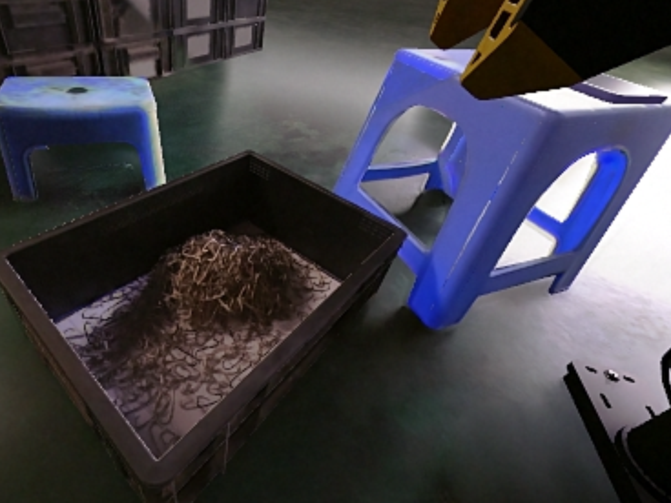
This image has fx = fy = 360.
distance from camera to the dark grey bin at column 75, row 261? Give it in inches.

11.9 inches

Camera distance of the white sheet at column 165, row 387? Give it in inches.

12.3 inches

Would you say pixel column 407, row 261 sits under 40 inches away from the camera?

yes

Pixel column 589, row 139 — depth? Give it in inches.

15.4 inches

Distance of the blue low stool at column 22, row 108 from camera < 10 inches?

no

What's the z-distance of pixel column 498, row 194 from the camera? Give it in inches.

15.2 inches

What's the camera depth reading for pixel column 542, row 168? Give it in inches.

15.0 inches

